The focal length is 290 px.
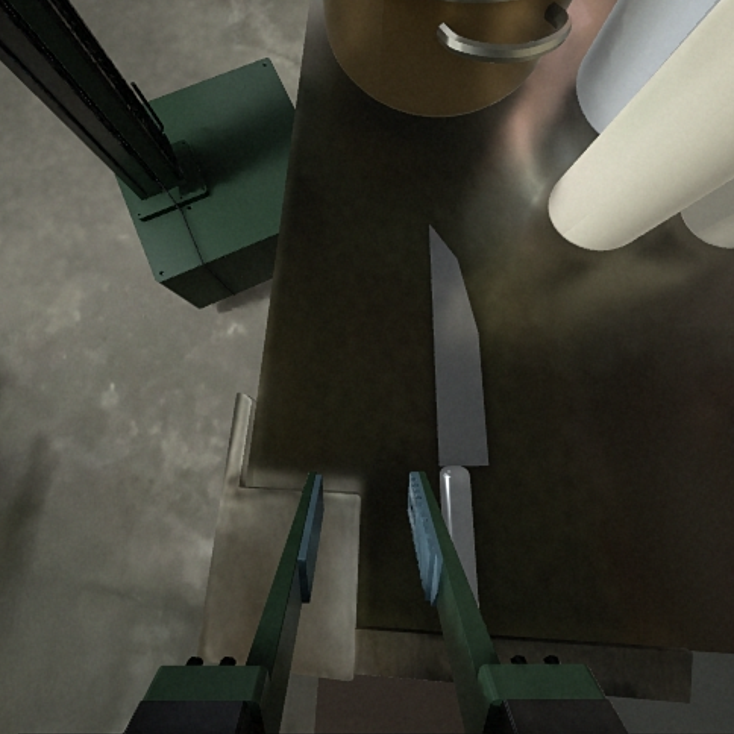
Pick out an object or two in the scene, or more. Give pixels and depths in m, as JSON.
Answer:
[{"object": "silver kitchen knife", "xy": [457, 445], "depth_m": 0.206}, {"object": "cream squeeze bottle", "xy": [672, 147], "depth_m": 0.159}]

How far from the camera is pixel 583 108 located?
0.261 metres

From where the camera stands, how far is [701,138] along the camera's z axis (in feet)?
0.492

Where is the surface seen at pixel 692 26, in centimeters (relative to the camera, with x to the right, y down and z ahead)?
(19.6, -20.6, 18.8)

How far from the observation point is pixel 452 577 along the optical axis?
9.5 cm

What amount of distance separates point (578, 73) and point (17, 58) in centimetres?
79.8

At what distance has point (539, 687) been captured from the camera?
0.212ft

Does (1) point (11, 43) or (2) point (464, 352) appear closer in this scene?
(2) point (464, 352)

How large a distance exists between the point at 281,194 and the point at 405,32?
0.670 m

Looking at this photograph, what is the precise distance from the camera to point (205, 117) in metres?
0.805

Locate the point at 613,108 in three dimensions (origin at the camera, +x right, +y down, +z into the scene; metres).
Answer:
(0.193, -0.203, 0.241)

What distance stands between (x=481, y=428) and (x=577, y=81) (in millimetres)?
314

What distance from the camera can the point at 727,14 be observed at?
13.3 centimetres

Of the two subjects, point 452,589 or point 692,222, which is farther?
point 692,222

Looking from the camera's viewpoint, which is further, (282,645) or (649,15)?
(649,15)

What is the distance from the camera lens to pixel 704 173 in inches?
6.37

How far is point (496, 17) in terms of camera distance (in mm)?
188

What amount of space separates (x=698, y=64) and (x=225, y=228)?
0.831 metres
